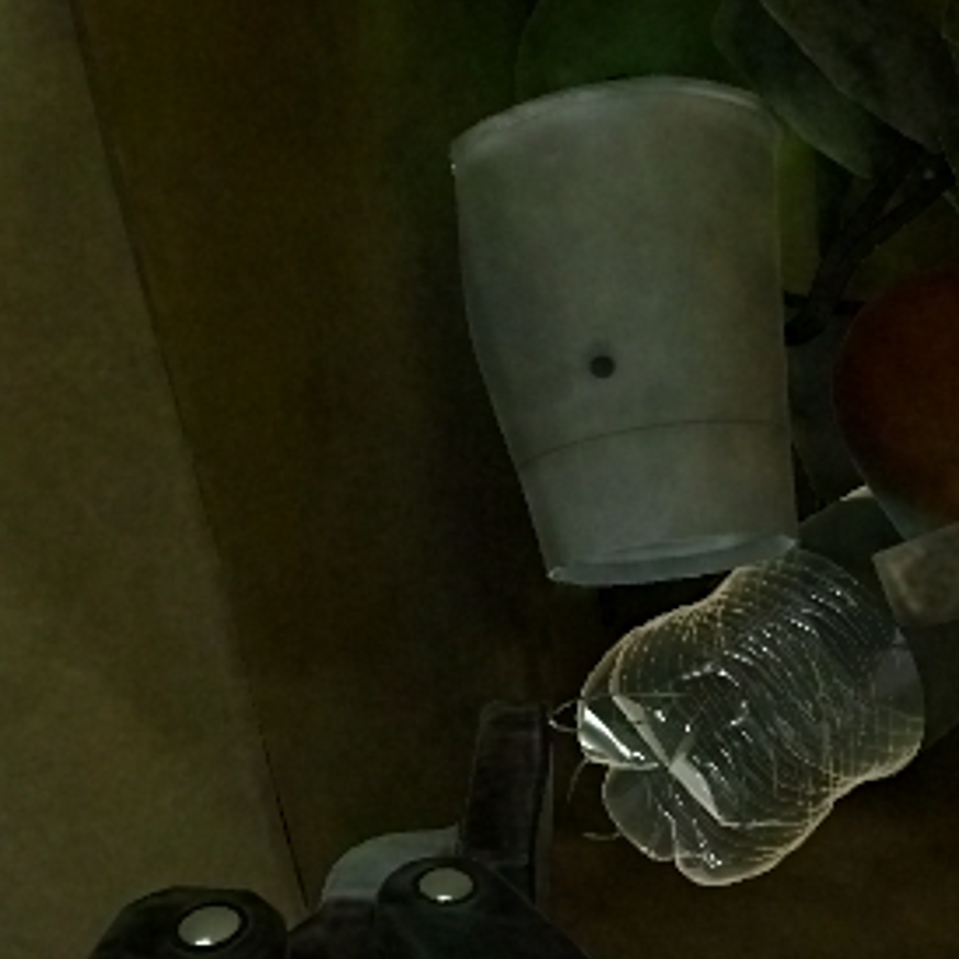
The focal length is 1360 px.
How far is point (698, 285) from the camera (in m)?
0.30
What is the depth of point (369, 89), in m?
0.33
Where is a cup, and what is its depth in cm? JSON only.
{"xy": [684, 257], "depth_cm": 30.6}
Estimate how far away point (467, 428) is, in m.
0.36
